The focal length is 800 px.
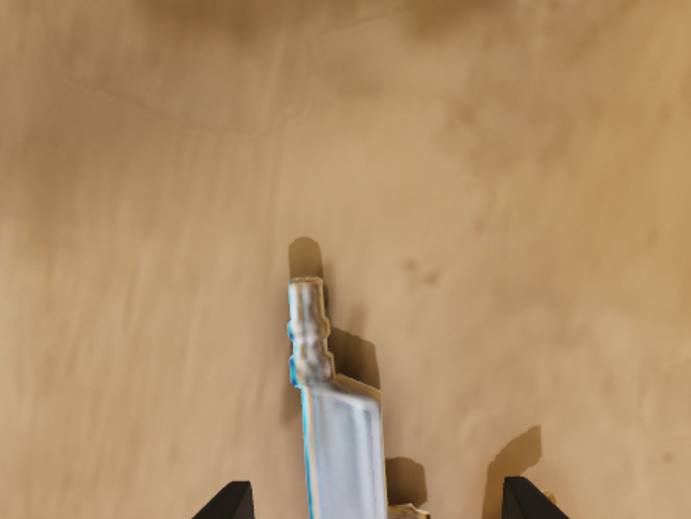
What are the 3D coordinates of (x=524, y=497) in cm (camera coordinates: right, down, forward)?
(2.3, 3.1, 10.2)

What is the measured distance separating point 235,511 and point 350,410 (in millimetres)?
98

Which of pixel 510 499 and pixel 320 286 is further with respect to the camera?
pixel 320 286

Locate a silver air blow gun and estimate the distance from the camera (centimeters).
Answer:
(334,450), 20.0 centimeters

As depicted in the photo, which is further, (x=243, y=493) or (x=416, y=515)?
(x=416, y=515)

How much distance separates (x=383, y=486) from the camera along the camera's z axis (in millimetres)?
203

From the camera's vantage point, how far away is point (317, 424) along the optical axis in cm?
20.0

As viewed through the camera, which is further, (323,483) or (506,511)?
(323,483)

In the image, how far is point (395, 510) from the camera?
0.215 meters

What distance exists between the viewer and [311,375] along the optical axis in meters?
0.200

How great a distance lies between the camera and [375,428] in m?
0.199

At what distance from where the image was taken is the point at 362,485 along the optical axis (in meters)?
0.201

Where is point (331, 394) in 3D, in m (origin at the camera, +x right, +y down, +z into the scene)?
(-0.003, 0.033, 0.199)

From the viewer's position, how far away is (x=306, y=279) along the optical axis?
0.200 m

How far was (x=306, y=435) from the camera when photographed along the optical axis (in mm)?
201

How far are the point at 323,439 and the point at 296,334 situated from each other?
0.027m
